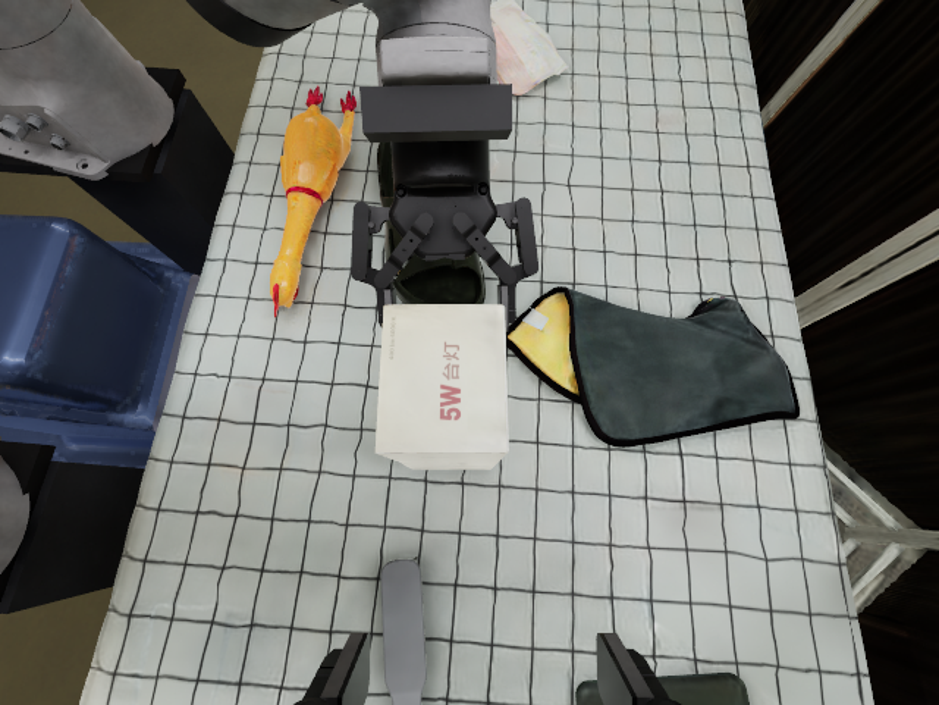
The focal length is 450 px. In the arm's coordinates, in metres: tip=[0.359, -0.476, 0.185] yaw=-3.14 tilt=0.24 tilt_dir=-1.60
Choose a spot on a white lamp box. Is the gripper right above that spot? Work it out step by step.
White lamp box: pixel (451, 345)
Spot straight below the gripper: (472, 556)
Error right in the picture ~ -0.017 m
Error up in the picture ~ 0.151 m
Picture right, in the arm's axes = (cos(yaw), sin(yaw)) = (cos(-3.14), sin(-3.14)) = (-1.000, -0.002)
Picture up, in the arm's axes = (-sin(yaw), cos(yaw)) = (0.002, -1.000)
Move = error right * picture right + error up * picture up = -0.017 * (-1.000, -0.002) + 0.151 * (0.002, -1.000) = (0.017, -0.151) m
Target = tip + move = (0.359, -0.476) + (0.017, -0.151) = (0.376, -0.627) m
Distance to move = sqrt(0.017**2 + (-0.151)**2) = 0.152 m
Lined up (within 0.02 m)? 0.152 >= 0.02, so no
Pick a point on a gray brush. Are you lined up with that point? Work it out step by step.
Gray brush: pixel (402, 605)
Spot straight below the gripper: (472, 556)
Error right in the picture ~ -0.062 m
Error up in the picture ~ -0.036 m
Picture right, in the arm's axes = (cos(yaw), sin(yaw)) = (cos(-3.14), sin(-3.14)) = (-1.000, -0.002)
Picture up, in the arm's axes = (-sin(yaw), cos(yaw)) = (0.002, -1.000)
Move = error right * picture right + error up * picture up = -0.062 * (-1.000, -0.002) + (-0.036) * (0.002, -1.000) = (0.062, 0.036) m
Target = tip + move = (0.359, -0.476) + (0.062, 0.036) = (0.421, -0.440) m
Distance to move = sqrt(0.062**2 + 0.036**2) = 0.072 m
Lined up (within 0.02 m)? 0.072 >= 0.02, so no
